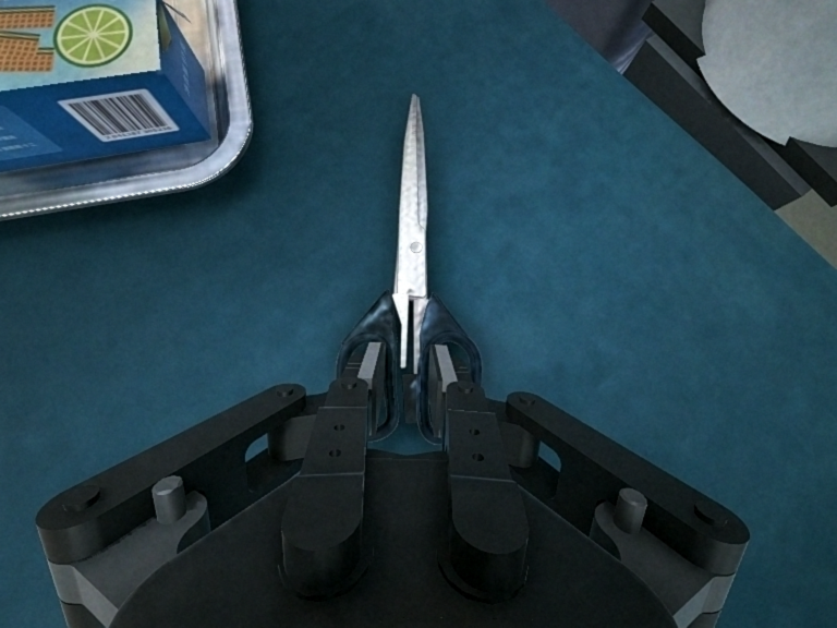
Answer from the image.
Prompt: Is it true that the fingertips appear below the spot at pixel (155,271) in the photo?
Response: Yes.

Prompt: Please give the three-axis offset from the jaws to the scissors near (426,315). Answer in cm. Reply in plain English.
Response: To bring the fingertips to the scissors near (426,315), the gripper must move 0.9 cm right, 1.9 cm up and 1.8 cm forward.

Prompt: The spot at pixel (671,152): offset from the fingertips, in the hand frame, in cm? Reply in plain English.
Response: Measured from the fingertips in the gripper frame, the spot at pixel (671,152) lies 16.1 cm right, 9.9 cm up and 9.5 cm forward.

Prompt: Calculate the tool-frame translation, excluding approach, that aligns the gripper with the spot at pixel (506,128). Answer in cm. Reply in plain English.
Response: The alignment correction needed for the spot at pixel (506,128) in the tool frame is 6.0 cm right and 11.3 cm up.

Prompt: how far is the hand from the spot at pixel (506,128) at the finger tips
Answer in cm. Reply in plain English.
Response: From the end effector fingertips to the spot at pixel (506,128) it is 16.2 cm.

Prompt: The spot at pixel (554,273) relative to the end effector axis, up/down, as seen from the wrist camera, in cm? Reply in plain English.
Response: From the hand camera's perspective, the spot at pixel (554,273) is offset from the gripper centerline by 3.2 cm up.

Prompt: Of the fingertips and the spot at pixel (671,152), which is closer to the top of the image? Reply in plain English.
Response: The spot at pixel (671,152) is nearer the top of the image than the fingertips.

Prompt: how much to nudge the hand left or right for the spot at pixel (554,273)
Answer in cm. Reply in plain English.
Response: The arm's lateral step to align the jaws with the spot at pixel (554,273) is 8.0 cm right.

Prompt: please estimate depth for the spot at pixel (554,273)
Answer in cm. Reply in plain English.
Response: In this image, the depth of the spot at pixel (554,273) is roughly 19.7 cm.

